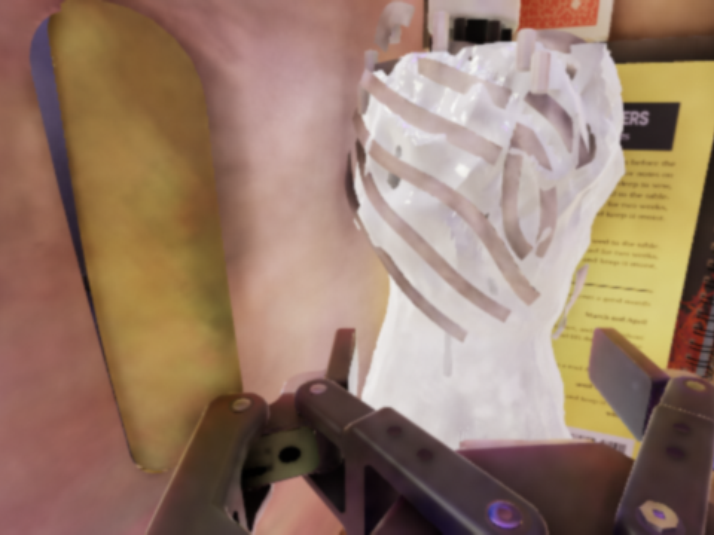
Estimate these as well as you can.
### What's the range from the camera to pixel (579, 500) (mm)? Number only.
77

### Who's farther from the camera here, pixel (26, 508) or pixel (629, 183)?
pixel (629, 183)

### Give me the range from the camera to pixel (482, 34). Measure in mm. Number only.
157

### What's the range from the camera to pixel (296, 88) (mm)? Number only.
146

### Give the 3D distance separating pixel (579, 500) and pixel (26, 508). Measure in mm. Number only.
102

